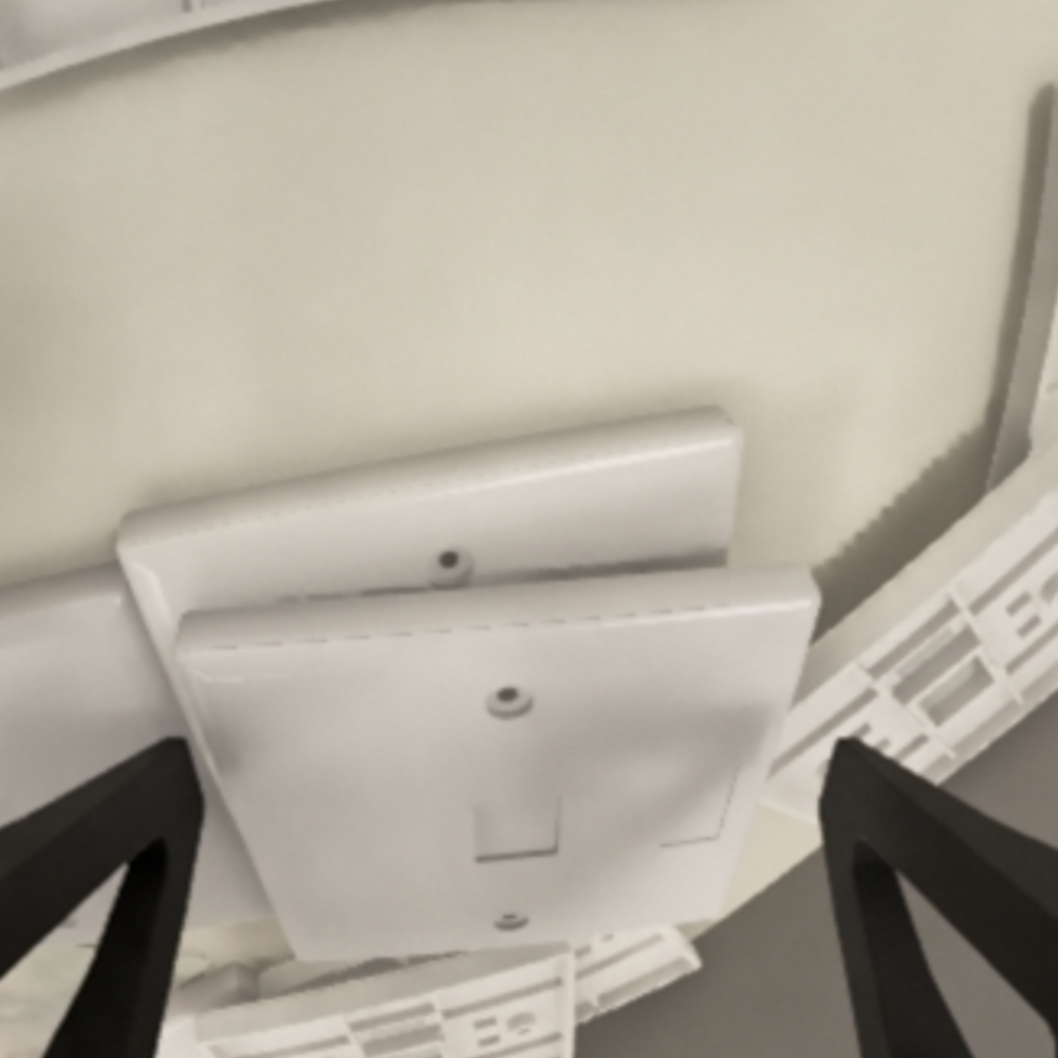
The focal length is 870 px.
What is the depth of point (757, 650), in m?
0.12
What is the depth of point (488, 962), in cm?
17.9
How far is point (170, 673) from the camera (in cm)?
11.9
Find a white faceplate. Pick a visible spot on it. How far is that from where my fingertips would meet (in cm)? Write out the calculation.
Where the fingertips would meet: at (510, 779), depth ≈ 11.6 cm
White faceplate: at (595, 761), depth ≈ 12.7 cm
Forward = object depth - fingertip depth = 12.7 - 11.6 = 1.1 cm
Right of the fingertips ≈ 1.3 cm
Down from the fingertips ≈ 0.0 cm
Total distance = √(forward² + right² + down²) = √(1.1² + 1.3² + 0.0²) = 1.7 cm
